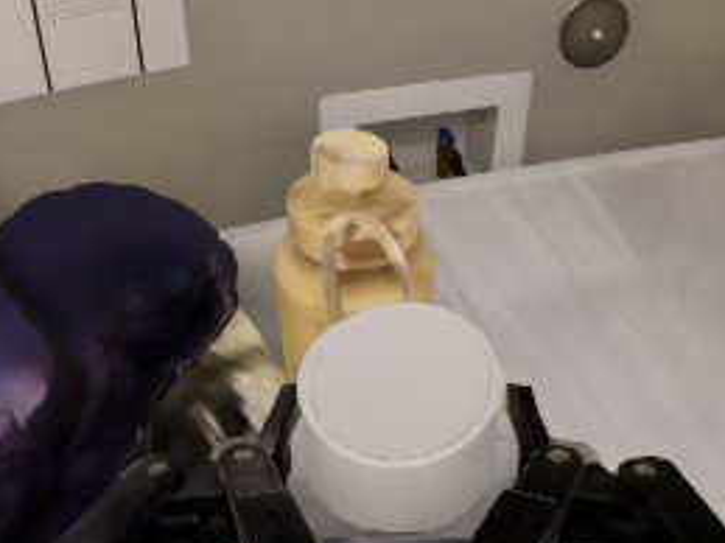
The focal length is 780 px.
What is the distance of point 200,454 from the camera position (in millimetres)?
459

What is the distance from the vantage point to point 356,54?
0.86 meters

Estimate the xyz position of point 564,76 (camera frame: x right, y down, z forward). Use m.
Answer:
(0.259, -0.256, 0.968)

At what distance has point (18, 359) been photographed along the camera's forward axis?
0.37 m

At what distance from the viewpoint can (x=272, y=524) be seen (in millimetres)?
138

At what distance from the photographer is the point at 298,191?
0.39 metres

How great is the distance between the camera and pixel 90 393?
40.1 cm

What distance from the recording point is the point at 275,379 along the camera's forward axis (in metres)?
0.50

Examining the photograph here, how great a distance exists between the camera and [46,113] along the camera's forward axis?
788 millimetres

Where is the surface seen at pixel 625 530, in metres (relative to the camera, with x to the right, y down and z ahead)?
(0.057, 0.057, 0.156)

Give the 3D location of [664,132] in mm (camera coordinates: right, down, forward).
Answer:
(445, -210, 1082)

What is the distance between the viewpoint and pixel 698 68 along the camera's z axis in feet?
3.36
